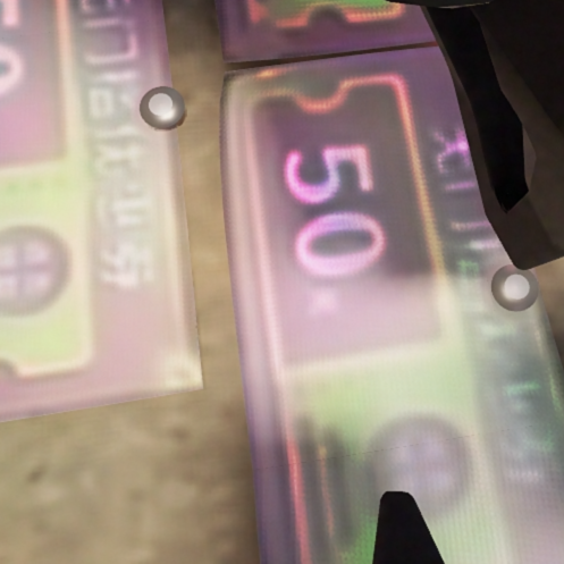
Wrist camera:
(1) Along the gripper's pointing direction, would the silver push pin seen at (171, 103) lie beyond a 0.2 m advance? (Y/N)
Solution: N
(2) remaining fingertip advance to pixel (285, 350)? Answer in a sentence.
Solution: The approach depth from the fingertips to pixel (285, 350) is about 0.037 m.
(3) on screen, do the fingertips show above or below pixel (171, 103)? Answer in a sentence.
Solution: The fingertips appear below pixel (171, 103) in the photo.
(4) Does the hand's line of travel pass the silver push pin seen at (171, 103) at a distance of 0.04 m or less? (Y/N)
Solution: N
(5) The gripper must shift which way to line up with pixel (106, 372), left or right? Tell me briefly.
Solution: Relative to the gripper, pixel (106, 372) is on the left.
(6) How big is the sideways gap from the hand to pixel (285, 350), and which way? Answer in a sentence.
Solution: The left/right gap between the gripper fingers and pixel (285, 350) measures 0.021 m to the left.
